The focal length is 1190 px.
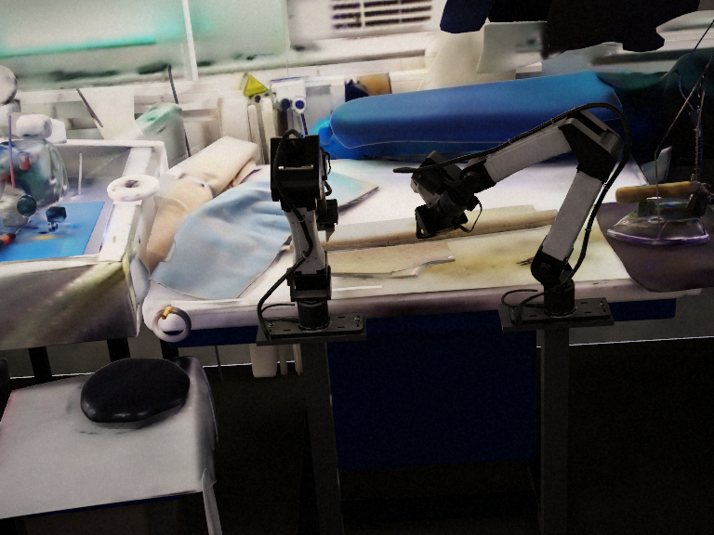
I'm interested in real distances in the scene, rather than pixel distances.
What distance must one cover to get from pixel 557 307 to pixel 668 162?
0.87 meters

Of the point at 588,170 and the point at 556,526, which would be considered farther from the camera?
the point at 556,526

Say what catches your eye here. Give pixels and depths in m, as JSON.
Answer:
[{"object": "light blue fabric panel", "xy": [249, 241], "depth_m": 2.779}]

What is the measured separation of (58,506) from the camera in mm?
2203

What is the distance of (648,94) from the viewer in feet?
10.24

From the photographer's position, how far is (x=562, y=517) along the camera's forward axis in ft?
8.69

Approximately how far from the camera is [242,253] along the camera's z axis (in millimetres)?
2753

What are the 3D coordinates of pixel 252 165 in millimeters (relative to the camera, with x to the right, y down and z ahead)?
(-283, -275, 3213)

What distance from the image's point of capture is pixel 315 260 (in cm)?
233.4

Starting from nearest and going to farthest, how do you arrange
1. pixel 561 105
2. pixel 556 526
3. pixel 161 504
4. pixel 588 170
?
pixel 588 170
pixel 161 504
pixel 556 526
pixel 561 105

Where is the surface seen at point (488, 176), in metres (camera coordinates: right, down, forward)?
(0.255, -0.178, 2.304)

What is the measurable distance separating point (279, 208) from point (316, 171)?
741 mm

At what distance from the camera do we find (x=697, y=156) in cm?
270.7

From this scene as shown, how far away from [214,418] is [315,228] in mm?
560

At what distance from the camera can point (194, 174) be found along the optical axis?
301.0 centimetres

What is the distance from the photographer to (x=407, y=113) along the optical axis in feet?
10.20

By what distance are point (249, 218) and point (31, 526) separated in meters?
0.92
